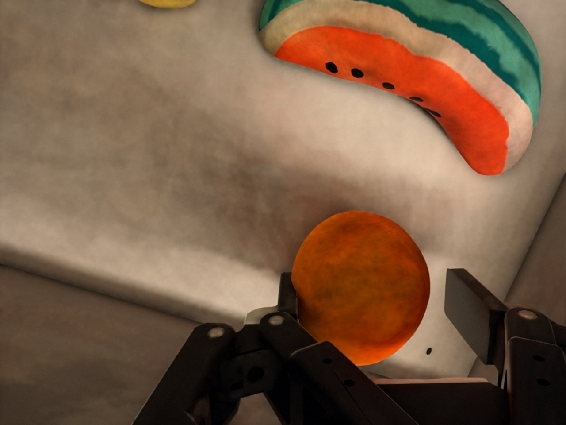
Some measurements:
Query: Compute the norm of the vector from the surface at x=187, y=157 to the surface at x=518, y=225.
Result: About 0.171 meters.
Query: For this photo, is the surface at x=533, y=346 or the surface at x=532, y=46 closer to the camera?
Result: The surface at x=533, y=346.
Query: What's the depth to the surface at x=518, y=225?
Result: About 0.192 meters.
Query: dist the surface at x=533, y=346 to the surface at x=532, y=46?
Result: About 0.121 meters.
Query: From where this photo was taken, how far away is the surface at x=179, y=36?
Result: About 0.174 meters.
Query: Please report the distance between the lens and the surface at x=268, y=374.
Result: About 0.114 meters.
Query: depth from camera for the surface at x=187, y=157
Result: About 0.186 meters.
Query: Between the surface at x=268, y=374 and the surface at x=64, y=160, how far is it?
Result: About 0.146 meters.
